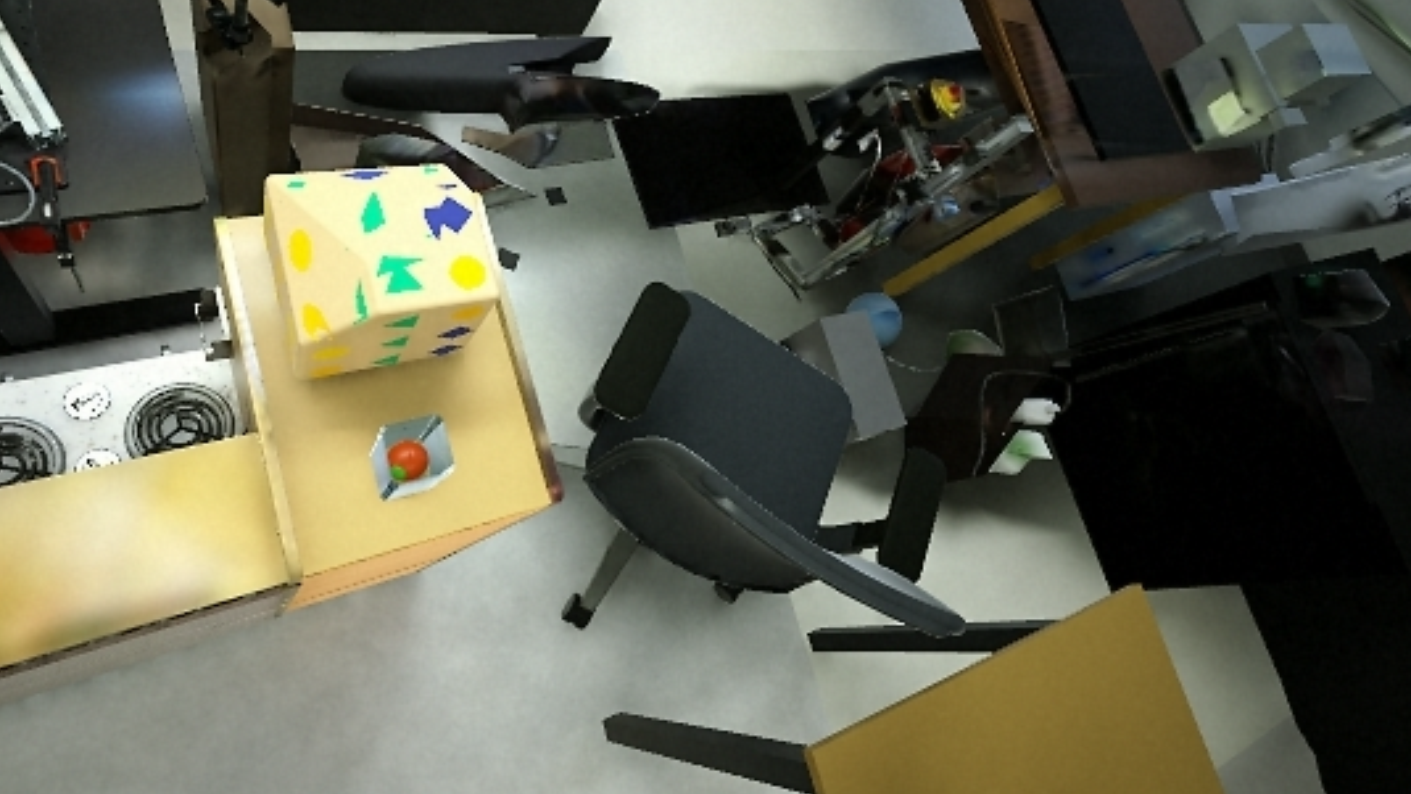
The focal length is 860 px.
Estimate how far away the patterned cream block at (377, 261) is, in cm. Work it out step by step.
Real span ≈ 20.5 cm
Edge pixels: (274, 280), (484, 242)
Span in the image = √((484 - 274)² + (280 - 242)²) = 213 px
Depth = focal length · real span / span in the image = 860 · 20.5 / 213 = 82.8 cm
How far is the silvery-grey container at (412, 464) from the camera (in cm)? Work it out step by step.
Real span ≈ 7.1 cm
Edge pixels: (402, 422), (419, 490)
Span in the image = √((419 - 402)² + (490 - 422)²) = 70 px
Depth = focal length · real span / span in the image = 860 · 7.1 / 70 = 87.2 cm
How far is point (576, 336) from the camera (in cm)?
214.8
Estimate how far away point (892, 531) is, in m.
1.497
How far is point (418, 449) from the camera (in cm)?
88.1
